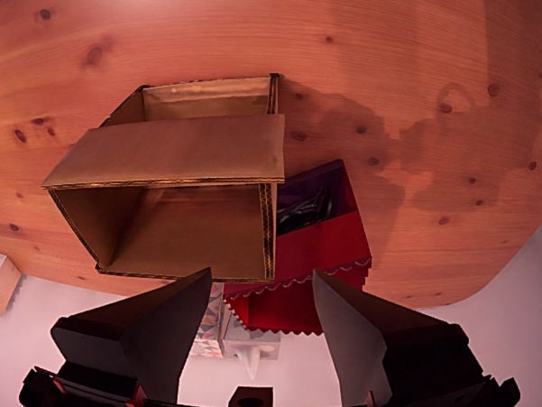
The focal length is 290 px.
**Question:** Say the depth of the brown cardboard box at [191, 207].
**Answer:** Approximately 10.5 inches.

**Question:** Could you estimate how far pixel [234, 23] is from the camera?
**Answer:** Approximately 9.4 inches.

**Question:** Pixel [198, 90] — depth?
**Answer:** Approximately 10.8 inches.

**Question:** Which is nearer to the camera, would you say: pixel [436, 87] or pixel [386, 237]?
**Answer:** Pixel [436, 87].

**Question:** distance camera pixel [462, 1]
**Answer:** Approximately 7.9 inches.

